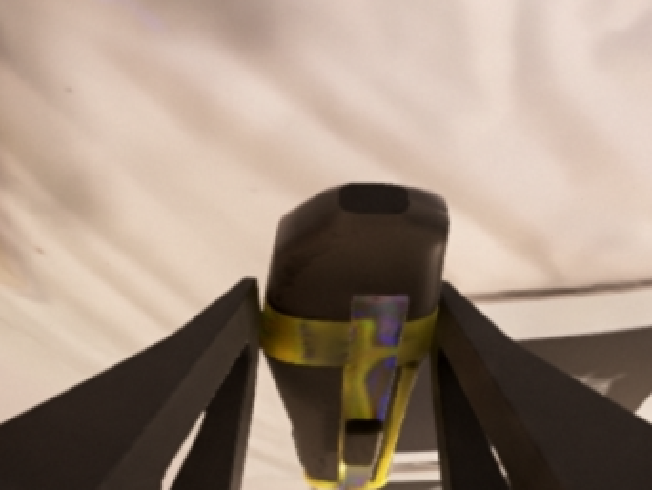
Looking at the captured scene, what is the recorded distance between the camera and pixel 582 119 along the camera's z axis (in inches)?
6.35

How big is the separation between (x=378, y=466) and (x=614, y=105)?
14.2 centimetres

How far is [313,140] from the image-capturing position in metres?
0.17

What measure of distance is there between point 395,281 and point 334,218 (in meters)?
0.02

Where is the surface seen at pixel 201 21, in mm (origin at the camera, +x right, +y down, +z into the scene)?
(-37, -64, 142)

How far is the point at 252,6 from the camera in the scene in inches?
5.45

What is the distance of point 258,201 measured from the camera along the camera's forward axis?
193 mm

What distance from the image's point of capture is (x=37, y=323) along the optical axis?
0.885 ft

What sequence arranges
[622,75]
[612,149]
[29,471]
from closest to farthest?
[29,471] → [622,75] → [612,149]

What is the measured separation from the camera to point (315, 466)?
0.16 metres

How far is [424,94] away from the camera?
0.16 meters

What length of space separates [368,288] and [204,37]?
0.10m

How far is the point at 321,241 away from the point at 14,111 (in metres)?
0.15

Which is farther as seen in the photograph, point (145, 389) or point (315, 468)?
point (315, 468)

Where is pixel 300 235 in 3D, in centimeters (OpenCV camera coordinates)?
(-0.4, -0.2, 9.1)

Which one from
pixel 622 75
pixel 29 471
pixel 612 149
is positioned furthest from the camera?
pixel 612 149

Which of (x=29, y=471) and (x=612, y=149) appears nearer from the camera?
(x=29, y=471)

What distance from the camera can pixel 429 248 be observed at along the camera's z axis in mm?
88

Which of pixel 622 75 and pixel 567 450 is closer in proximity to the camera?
pixel 567 450

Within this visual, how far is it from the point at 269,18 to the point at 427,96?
55 millimetres

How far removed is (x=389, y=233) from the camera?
86 mm

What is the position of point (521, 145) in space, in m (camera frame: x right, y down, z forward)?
(0.067, -0.033, 0.171)

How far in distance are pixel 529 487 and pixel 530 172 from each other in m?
0.15
